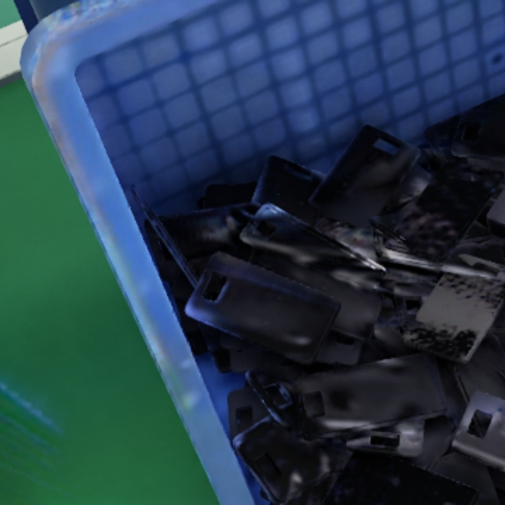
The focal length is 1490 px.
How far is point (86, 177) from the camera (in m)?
0.499
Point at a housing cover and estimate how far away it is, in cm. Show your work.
Pixel: (399, 396)
Opposite edges: (297, 410), (441, 382)
Apparent size = √((441 − 297)² + (410 − 382)²) = 147 px
Physical size ≈ 6.8 cm
Distance = focal length × physical size / apparent size = 1490 × 6.8 / 147 = 68.9 cm
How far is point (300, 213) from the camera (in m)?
0.750
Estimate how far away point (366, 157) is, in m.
0.784
